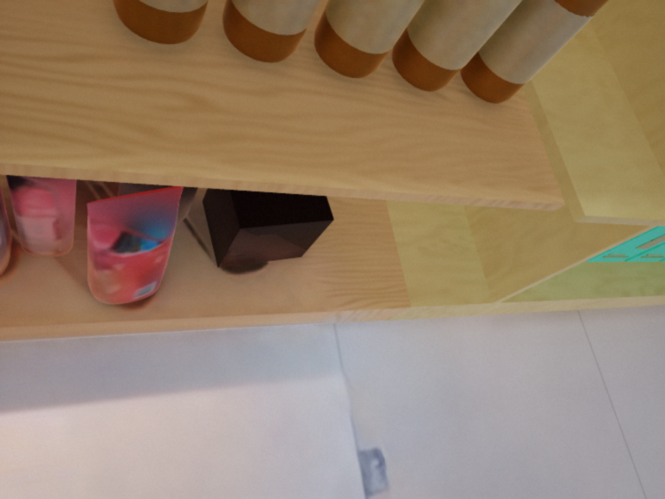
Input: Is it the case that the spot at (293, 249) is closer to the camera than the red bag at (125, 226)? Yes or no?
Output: no
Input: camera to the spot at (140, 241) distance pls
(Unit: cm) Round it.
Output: 55
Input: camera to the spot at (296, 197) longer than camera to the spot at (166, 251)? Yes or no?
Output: yes
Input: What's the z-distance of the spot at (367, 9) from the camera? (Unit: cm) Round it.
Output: 42
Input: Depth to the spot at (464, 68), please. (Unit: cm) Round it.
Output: 56
